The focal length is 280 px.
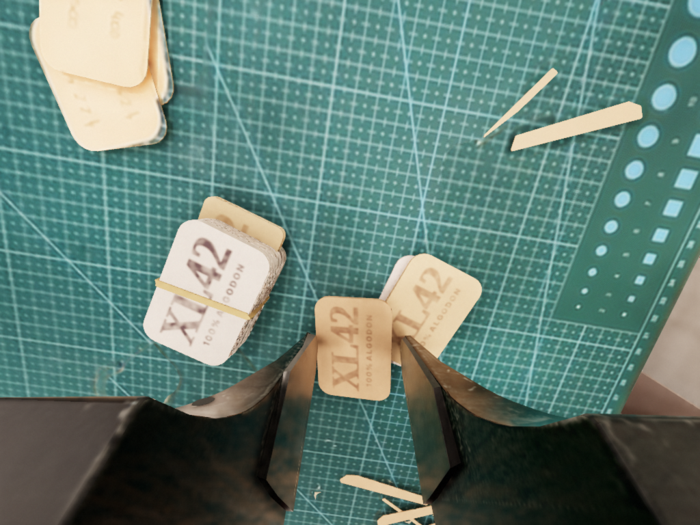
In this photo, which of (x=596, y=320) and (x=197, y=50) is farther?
(x=596, y=320)

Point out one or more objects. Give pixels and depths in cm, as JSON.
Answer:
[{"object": "loose offcut", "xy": [556, 130], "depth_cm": 12.2}]

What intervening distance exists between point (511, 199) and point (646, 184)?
0.062m

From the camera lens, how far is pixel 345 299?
140 millimetres

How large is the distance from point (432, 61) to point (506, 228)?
82 millimetres

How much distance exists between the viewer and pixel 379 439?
168 mm

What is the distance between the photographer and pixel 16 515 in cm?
2.4

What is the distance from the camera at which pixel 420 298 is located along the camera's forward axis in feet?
0.457

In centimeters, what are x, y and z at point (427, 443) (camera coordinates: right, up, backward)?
(2.6, -6.0, -9.2)

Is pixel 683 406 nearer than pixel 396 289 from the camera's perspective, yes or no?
No

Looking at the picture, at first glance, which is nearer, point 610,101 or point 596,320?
point 610,101

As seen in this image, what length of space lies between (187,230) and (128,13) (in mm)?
89

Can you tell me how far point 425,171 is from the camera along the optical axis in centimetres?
12.9

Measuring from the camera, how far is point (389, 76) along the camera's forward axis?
119mm

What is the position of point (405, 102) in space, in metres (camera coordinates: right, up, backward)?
(0.024, 0.070, -0.121)

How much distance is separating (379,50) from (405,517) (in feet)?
0.863

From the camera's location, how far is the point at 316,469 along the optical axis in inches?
6.85

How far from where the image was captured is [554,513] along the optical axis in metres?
0.037
